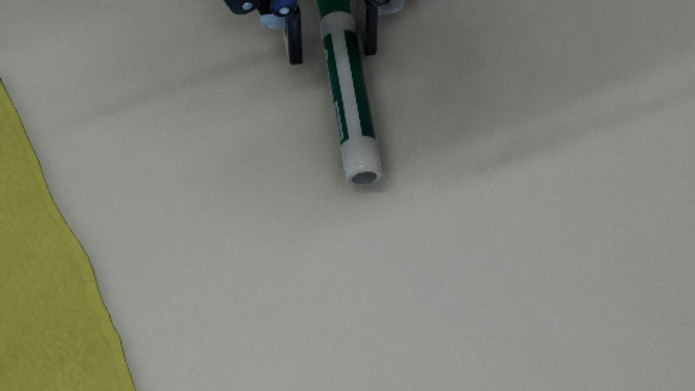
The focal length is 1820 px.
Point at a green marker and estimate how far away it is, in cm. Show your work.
Pixel: (339, 55)
Edges: (331, 101), (368, 95)
Apparent size = sqrt((368 - 331)^2 + (101 - 95)^2) = 37 px
Physical size: about 1.8 cm
Depth = focal length * physical size / apparent size = 1820 * 1.8 / 37 = 88.5 cm
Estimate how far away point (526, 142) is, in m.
0.899
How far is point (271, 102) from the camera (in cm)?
90.6
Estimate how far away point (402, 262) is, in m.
0.863
